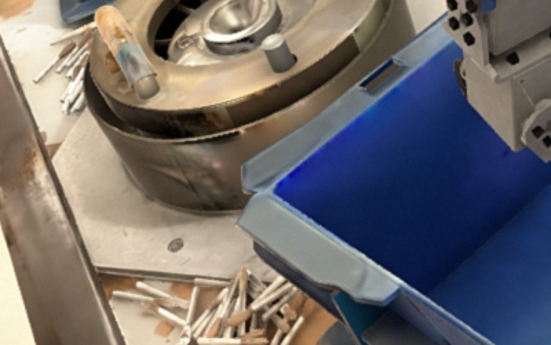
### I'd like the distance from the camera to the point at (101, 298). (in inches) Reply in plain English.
23.6 inches or so.

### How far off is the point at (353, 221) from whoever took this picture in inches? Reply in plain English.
18.2 inches from the camera.

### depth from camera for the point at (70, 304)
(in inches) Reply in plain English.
It's about 23.8 inches away.

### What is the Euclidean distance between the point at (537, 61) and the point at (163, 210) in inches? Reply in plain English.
Close to 14.1 inches.

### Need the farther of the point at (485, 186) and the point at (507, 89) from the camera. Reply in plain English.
The point at (485, 186) is deeper.

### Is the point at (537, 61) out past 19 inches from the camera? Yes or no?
no

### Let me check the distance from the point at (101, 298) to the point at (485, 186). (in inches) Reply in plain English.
~9.1 inches

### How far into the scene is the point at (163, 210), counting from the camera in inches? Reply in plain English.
It's roughly 25.1 inches from the lens.

